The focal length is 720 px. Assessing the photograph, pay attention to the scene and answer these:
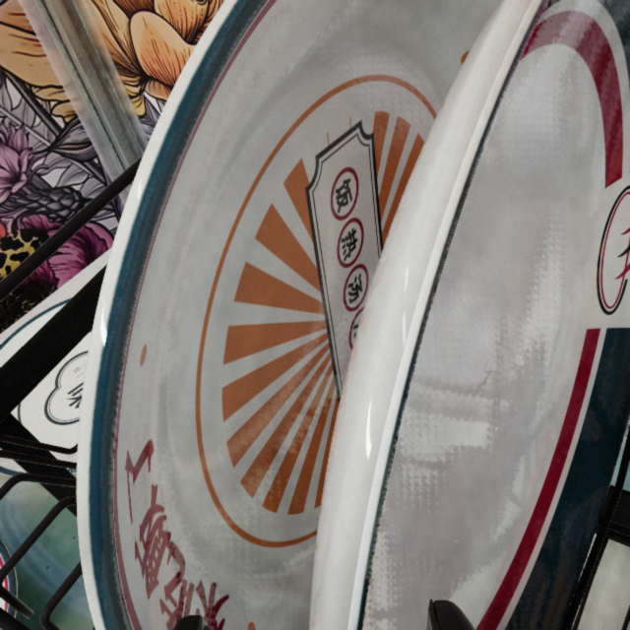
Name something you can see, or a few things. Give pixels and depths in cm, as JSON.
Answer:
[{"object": "black wire dish rack", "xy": [51, 337], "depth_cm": 28.7}]

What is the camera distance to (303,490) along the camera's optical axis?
0.20 meters

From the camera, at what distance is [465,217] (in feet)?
0.44

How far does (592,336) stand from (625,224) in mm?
36

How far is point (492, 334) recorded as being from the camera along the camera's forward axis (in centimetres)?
16.6

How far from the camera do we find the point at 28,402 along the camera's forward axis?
0.61 m

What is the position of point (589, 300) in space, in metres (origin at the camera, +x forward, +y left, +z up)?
(0.225, -0.085, 0.004)

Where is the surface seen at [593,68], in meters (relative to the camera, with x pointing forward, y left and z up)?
(0.166, -0.064, 0.056)

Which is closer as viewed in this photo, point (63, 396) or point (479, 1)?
point (479, 1)

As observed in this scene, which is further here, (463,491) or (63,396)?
(63,396)

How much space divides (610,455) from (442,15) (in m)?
0.15

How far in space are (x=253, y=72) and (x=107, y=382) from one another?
0.06m

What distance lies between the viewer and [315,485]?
200 millimetres

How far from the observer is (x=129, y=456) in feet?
0.39

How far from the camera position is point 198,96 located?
0.10m

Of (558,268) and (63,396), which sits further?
(63,396)

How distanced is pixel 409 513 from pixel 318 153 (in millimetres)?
80

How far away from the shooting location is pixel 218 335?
5.79 inches
